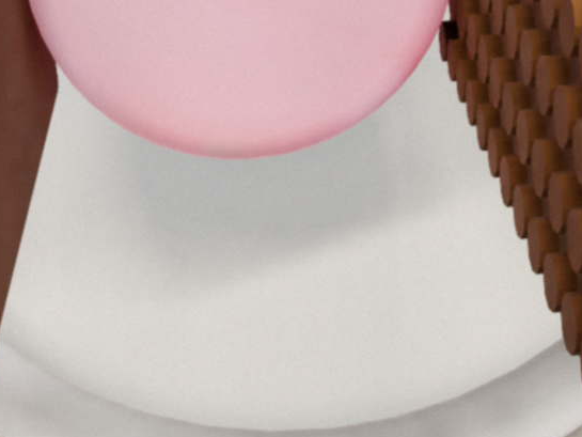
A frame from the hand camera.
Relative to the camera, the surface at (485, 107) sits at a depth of 8.6 centimetres.
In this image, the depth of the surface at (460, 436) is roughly 11.3 centimetres.
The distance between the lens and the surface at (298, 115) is 9.4 centimetres.
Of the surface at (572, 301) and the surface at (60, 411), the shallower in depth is the surface at (572, 301).
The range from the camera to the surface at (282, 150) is 9.6 centimetres.
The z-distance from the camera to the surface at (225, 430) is 11.4 centimetres.
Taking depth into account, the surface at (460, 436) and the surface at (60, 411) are 3.5 centimetres apart.
